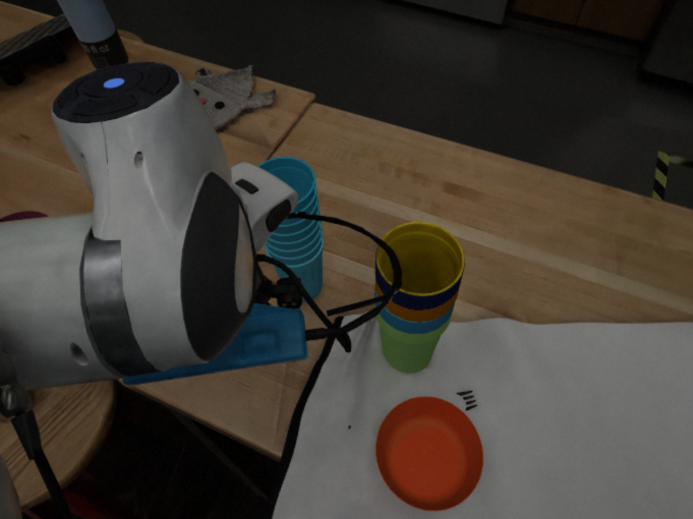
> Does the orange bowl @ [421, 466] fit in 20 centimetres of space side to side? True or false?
true
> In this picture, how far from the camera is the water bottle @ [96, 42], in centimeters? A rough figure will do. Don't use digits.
ninety-three centimetres
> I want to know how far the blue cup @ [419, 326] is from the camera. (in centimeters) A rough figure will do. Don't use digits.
fifty-two centimetres
